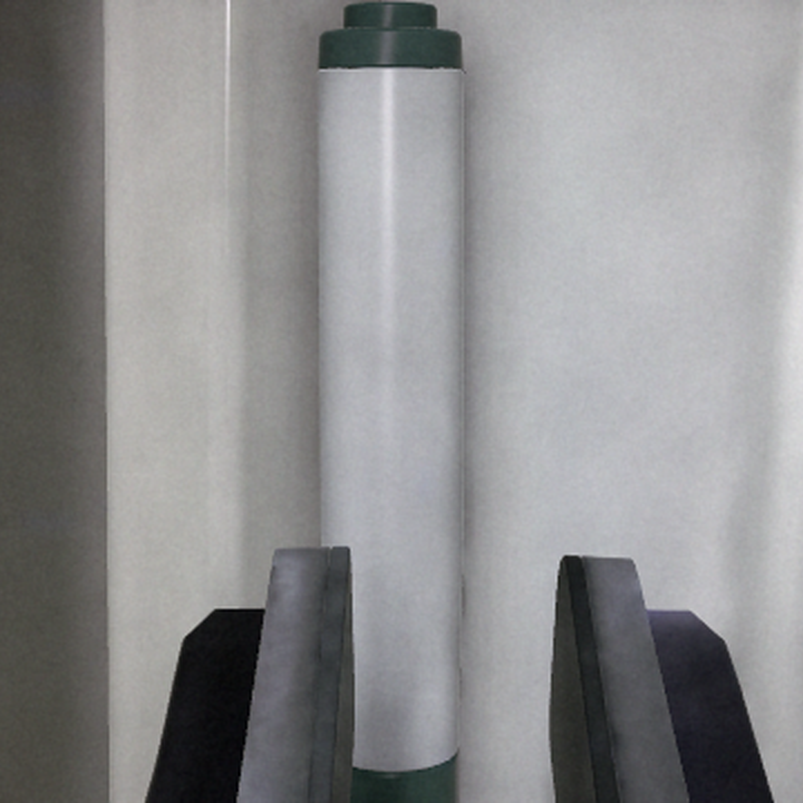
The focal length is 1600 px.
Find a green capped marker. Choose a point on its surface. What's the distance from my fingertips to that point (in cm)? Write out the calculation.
Where the fingertips would meet: pixel (451, 637), depth ≈ 14.4 cm
Green capped marker: pixel (387, 85), depth ≈ 18.8 cm
Forward = object depth - fingertip depth = 18.8 - 14.4 = 4.4 cm
Right of the fingertips ≈ -0.7 cm
Down from the fingertips ≈ -5.8 cm
Total distance = sqrt(forward^2 + right^2 + down^2) = sqrt(4.4^2 + (-0.7)^2 + (-5.8)^2) = 7.3 cm
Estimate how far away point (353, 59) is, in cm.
18.9
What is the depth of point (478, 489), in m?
0.208
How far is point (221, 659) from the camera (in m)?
0.129
